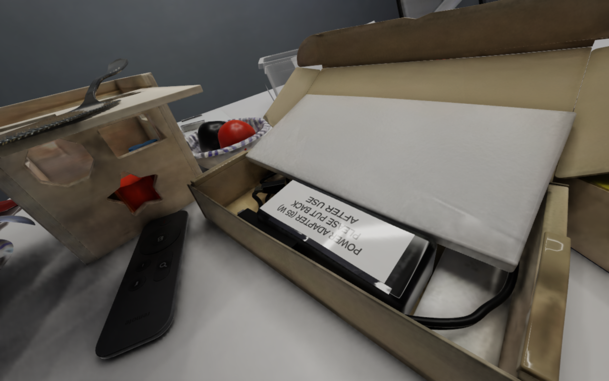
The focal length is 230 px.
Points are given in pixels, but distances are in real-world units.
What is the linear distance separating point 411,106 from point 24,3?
189.0 cm

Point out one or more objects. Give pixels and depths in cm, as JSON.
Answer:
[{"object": "silver cake server", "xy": [113, 69], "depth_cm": 21.7}, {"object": "black remote control", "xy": [140, 301], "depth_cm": 16.9}, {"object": "white rectangular slab", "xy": [462, 159], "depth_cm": 14.9}]

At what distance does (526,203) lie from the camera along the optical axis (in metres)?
0.120

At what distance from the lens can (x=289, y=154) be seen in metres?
0.224

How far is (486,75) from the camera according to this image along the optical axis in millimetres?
192

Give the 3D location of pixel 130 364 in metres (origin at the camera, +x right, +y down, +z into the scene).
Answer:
(-0.108, 0.108, 0.142)

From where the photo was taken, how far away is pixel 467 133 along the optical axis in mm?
159

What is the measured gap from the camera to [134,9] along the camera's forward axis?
1.331m

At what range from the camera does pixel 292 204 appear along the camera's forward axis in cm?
17.2

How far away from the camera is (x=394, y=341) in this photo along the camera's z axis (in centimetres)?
10.9

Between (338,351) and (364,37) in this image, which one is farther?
(364,37)

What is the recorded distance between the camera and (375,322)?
0.367 ft

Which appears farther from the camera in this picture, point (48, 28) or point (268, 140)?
point (48, 28)

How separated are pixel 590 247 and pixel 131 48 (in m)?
1.954

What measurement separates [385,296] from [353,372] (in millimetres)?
43

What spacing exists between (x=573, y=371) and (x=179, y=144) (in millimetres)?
331

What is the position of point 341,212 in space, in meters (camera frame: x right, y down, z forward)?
(0.025, 0.015, 0.157)

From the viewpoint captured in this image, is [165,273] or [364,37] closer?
[165,273]
